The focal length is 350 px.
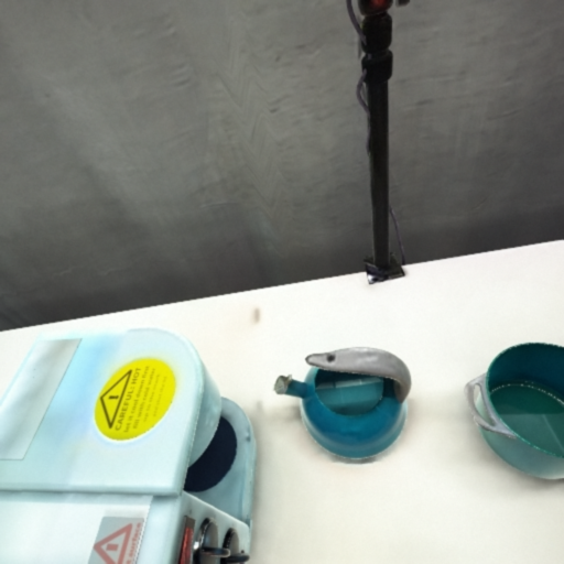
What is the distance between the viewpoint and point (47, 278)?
0.854 m

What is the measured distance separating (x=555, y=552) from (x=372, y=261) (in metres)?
0.391

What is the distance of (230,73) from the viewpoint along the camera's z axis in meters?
0.555

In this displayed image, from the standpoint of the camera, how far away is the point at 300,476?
15.79 inches

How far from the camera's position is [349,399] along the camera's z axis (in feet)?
1.456

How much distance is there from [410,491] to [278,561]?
0.151 metres

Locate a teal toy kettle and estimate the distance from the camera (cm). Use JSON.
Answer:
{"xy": [360, 421], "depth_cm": 36.1}

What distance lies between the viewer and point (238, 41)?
516mm

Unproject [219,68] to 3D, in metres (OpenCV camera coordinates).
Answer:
(-0.097, -0.334, 0.555)

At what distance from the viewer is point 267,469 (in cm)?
41.3

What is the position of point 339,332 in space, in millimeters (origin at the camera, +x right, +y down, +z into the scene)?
(84, 72, 512)

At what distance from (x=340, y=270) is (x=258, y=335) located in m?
0.389

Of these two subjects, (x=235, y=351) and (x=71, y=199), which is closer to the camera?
(x=235, y=351)

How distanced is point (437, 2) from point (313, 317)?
0.491 metres

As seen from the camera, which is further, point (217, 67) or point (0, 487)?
point (217, 67)

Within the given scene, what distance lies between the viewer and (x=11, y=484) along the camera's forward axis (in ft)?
0.803

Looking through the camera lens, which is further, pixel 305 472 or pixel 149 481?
pixel 305 472

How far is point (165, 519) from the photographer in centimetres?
21.7
